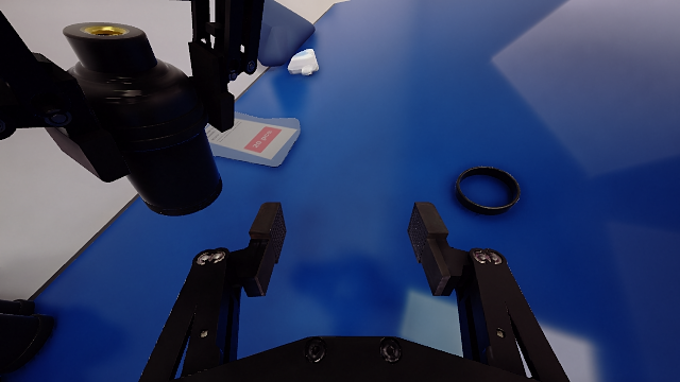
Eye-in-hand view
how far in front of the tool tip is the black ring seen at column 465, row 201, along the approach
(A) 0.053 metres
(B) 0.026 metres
(A)

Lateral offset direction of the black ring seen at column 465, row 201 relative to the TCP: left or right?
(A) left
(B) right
(B)

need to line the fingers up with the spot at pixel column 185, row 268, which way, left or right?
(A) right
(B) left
(B)

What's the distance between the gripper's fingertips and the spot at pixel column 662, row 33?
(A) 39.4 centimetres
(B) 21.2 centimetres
(A)

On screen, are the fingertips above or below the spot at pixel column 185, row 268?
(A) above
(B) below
(A)

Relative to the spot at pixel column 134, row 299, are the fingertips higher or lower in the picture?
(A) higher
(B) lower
(A)

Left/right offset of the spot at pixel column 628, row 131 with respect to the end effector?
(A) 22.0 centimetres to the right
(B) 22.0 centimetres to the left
(A)

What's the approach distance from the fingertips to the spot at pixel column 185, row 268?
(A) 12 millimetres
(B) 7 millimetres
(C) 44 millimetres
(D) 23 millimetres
(C)

